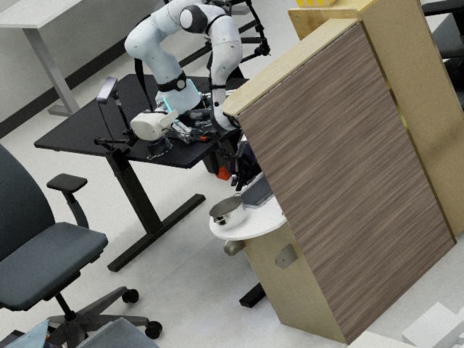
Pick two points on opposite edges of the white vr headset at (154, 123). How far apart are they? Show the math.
Actual span ≈ 11.1 cm
Edges: (154, 111), (154, 140)
Span in the image = 140 − 111 = 29 px
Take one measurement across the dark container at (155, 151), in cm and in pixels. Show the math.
Actual span ≈ 8.8 cm
Edges: (148, 150), (169, 141)
Span in the image = √((169 − 148)² + (150 − 141)²) = 23 px
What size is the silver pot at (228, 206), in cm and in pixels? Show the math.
Actual span ≈ 11.8 cm
Edges: (214, 219), (244, 204)
Span in the image = √((244 − 214)² + (219 − 204)²) = 34 px
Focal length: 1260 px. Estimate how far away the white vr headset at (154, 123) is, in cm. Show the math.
Distance from the camera = focal length × actual span ÷ span in the image = 1260 × 11.1 ÷ 29 = 482.3 cm
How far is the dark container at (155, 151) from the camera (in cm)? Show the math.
Distance from the camera = focal length × actual span ÷ span in the image = 1260 × 8.8 ÷ 23 = 482.1 cm
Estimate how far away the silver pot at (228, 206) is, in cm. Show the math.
Distance from the camera = focal length × actual span ÷ span in the image = 1260 × 11.8 ÷ 34 = 437.3 cm
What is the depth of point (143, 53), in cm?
484.7
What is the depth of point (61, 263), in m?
4.969
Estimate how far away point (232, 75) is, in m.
5.273
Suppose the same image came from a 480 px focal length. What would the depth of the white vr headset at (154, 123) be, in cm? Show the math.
Distance from the camera = focal length × actual span ÷ span in the image = 480 × 11.1 ÷ 29 = 183.7 cm
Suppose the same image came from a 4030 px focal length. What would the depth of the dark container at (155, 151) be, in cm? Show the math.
Distance from the camera = focal length × actual span ÷ span in the image = 4030 × 8.8 ÷ 23 = 1541.9 cm
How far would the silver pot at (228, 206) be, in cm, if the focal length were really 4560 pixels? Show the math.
Distance from the camera = focal length × actual span ÷ span in the image = 4560 × 11.8 ÷ 34 = 1582.6 cm
